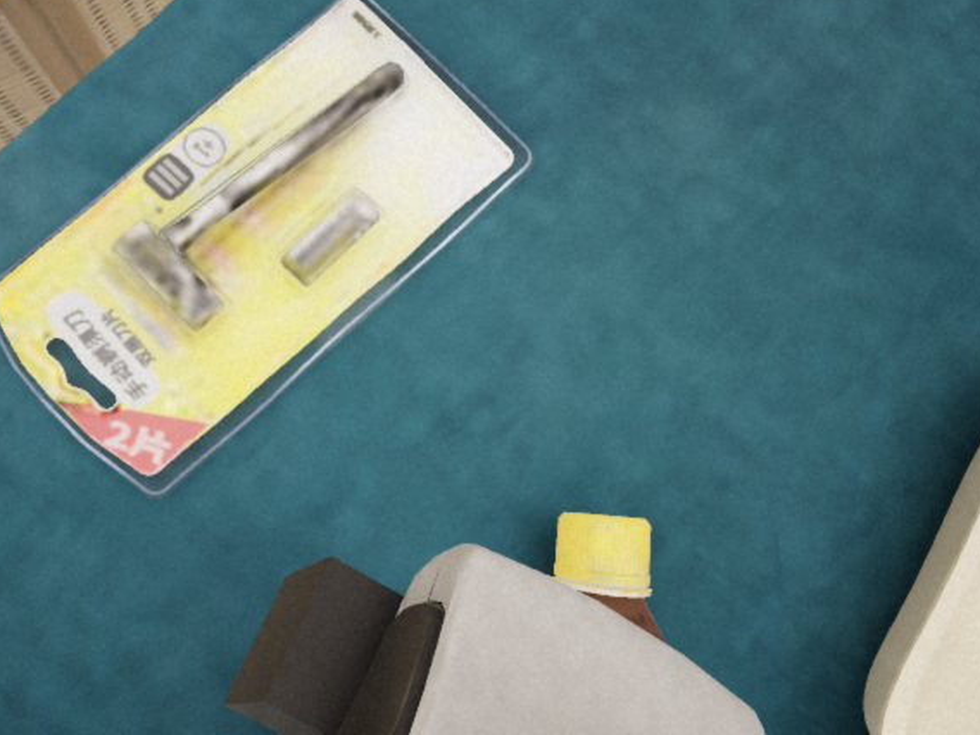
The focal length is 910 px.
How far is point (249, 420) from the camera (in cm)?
33.2
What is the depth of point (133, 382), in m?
0.330
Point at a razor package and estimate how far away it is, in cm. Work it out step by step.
Position in the image: (156, 254)
Edges: (53, 412), (443, 65)
Apparent size = sqrt((443 - 53)^2 + (412 - 65)^2) = 522 px
Real size ≈ 19.8 cm
Depth = focal length * real size / apparent size = 910 * 19.8 / 522 = 34.5 cm
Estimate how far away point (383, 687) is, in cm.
13.8
